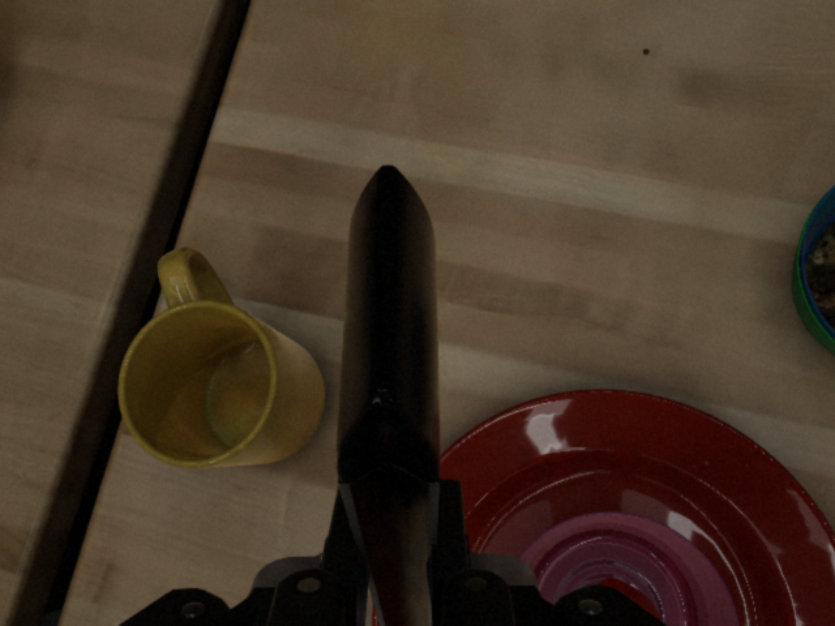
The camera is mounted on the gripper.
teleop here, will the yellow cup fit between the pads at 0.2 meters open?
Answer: yes
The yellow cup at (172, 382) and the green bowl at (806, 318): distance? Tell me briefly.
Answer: The yellow cup at (172, 382) and the green bowl at (806, 318) are 0.363 meters apart.
